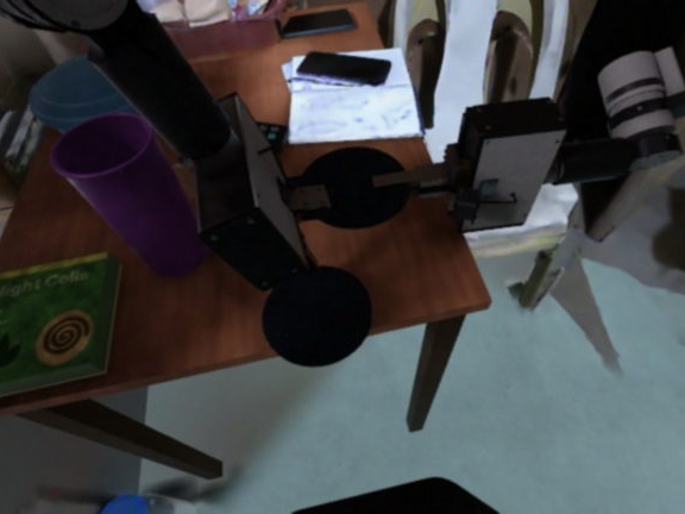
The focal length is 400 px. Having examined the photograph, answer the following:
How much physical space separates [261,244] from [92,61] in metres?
0.137

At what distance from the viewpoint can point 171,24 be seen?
72.9 cm

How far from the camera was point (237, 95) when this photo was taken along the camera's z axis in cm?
33.5

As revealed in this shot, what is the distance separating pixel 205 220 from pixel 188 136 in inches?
2.12

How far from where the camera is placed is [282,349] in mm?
409

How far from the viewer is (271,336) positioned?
0.418m

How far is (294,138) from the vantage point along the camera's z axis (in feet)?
2.019

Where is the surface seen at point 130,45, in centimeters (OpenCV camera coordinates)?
(-11.0, -11.0, 21.6)

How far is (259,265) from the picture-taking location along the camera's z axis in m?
0.300

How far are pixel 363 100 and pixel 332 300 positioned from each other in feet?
1.254

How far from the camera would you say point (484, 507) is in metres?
0.686

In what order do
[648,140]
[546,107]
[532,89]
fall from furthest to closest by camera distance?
[532,89]
[648,140]
[546,107]

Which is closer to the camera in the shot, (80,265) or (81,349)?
(81,349)

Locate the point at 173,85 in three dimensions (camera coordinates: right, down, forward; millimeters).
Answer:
(-96, -98, 234)

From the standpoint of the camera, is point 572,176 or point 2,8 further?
point 572,176

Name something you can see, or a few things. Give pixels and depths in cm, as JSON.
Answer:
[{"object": "open white notebook", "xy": [318, 112], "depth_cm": 65.0}, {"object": "black phone", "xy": [341, 14], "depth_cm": 83.7}, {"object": "green box", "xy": [69, 334], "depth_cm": 42.5}, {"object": "purple plastic cup", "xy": [144, 205], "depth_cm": 39.4}]

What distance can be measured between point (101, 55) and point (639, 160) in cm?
47.8

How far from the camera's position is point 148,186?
1.263 ft
